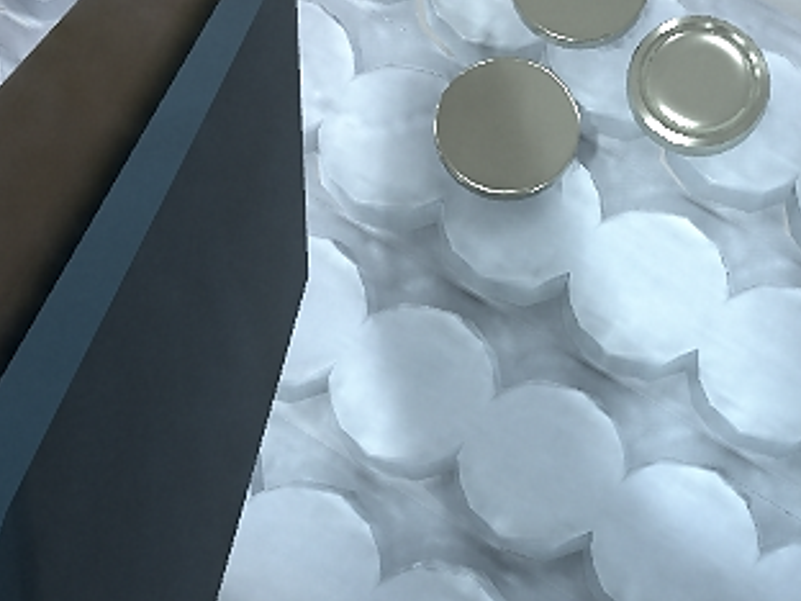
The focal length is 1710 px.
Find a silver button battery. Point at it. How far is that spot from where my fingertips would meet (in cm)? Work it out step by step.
Where the fingertips would meet: at (559, 116), depth ≈ 9.5 cm
Silver button battery: at (519, 139), depth ≈ 13.3 cm
Ahead = object depth - fingertip depth = 13.3 - 9.5 = 3.8 cm
Right of the fingertips ≈ -0.3 cm
Down from the fingertips ≈ 0.2 cm
Straight-line distance = √(ahead² + right² + down²) = √(3.8² + (-0.3)² + 0.2²) = 3.8 cm
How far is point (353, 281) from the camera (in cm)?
13.3
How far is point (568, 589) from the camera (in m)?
0.130
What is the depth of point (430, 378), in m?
0.131
